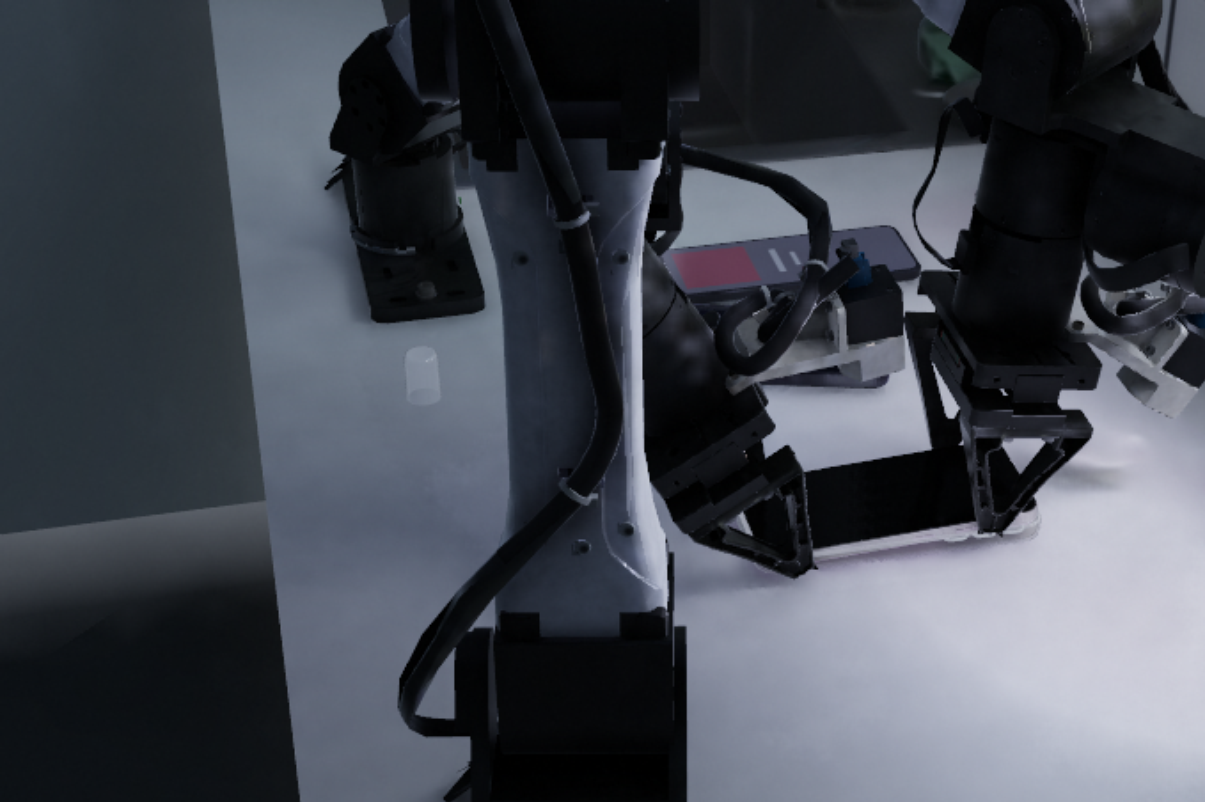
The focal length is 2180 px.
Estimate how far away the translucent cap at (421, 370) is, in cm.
124.0
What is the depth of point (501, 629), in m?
0.798
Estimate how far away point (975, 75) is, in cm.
157.7
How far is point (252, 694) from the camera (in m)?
2.367
